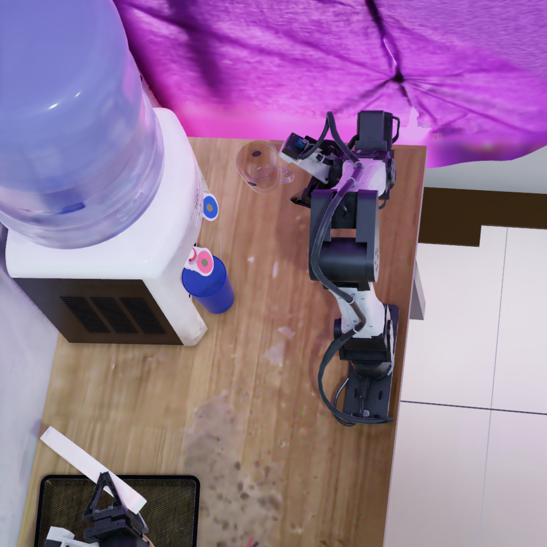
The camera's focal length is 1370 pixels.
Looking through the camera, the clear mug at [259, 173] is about 7.9 ft away.
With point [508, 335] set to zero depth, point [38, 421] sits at -2.1 ft.
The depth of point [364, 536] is 7.1 ft.
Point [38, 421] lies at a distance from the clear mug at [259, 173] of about 1.9 ft.
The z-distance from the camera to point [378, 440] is 7.2 ft.
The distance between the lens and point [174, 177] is 6.7 ft.
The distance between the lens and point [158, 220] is 6.6 ft.
